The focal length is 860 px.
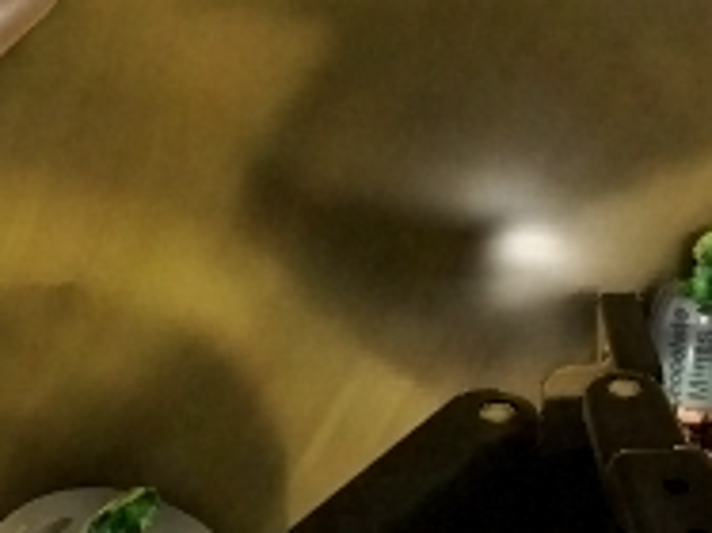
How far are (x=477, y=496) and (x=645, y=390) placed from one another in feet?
0.093

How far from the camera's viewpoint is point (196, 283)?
17.9cm

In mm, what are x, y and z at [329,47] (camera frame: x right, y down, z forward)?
(-4, -39, 157)

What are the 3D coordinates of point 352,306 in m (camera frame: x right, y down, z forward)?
(0.000, 0.008, 0.175)

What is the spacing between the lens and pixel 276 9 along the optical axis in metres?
0.157

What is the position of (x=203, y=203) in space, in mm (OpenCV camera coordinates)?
(-28, -12, 172)

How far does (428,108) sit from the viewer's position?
0.518ft

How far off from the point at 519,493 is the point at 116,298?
9.9cm

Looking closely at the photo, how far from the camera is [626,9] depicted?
14.5cm

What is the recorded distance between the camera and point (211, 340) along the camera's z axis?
7.20 inches

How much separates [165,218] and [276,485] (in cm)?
6.3

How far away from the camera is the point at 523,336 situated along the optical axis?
17.1 centimetres

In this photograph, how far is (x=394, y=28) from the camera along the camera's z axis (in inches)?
6.06

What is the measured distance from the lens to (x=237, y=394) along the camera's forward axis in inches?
7.34

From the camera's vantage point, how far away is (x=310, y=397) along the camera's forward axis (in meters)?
0.184
